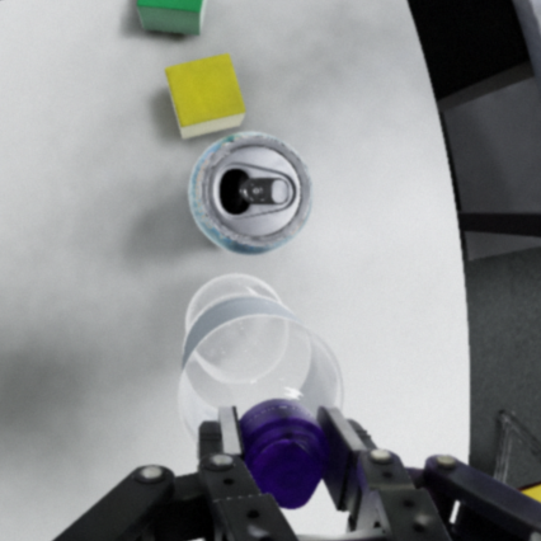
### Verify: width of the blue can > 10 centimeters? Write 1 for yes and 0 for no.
0

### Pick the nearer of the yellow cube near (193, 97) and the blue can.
the blue can

